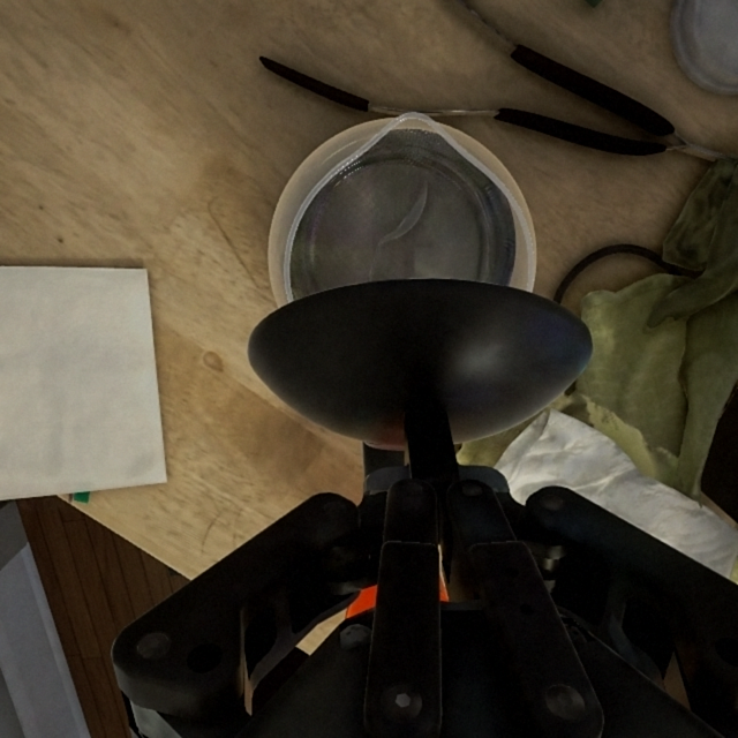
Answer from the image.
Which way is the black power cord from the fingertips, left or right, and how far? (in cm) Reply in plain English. 13.3 centimeters right, more or less.
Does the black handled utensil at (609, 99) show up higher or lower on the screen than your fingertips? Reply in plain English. In the image, the black handled utensil at (609, 99) appears higher than the fingertips.
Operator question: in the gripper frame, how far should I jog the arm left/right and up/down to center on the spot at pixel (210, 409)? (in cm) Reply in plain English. It's 13.9 centimeters left and 13.6 centimeters down in the gripper's frame.
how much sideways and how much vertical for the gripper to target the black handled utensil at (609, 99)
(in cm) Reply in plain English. That's 13.7 centimeters right and 8.2 centimeters up.
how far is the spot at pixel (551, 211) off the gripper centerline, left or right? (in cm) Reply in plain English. 11.1 centimeters right or so.
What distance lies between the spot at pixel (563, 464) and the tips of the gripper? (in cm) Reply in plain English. Around 25.0 centimeters, I'd say.
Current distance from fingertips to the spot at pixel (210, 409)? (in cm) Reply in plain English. The spot at pixel (210, 409) is 31.4 centimeters away.
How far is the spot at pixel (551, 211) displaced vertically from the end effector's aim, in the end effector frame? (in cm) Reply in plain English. You need 1.0 centimeters up.
